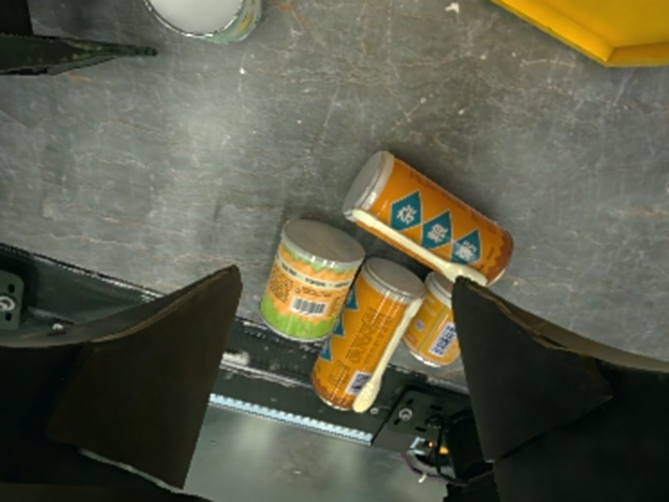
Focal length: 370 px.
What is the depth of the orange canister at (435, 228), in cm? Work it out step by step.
True span ≈ 6.4 cm
Edges: (416, 258), (457, 197)
Apparent span = √((457 - 416)² + (258 - 197)²) = 73 px
Depth = focal length · true span / apparent span = 370 · 6.4 / 73 = 32.4 cm
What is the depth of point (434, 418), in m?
0.428
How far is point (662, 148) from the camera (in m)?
0.356
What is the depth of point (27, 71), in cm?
24.9
